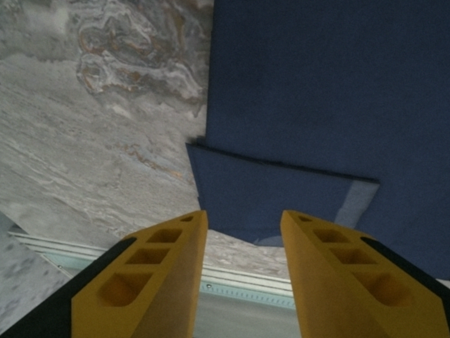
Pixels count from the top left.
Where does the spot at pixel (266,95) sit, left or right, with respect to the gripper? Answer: right
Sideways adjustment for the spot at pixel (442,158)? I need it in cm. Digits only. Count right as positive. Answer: 15.1
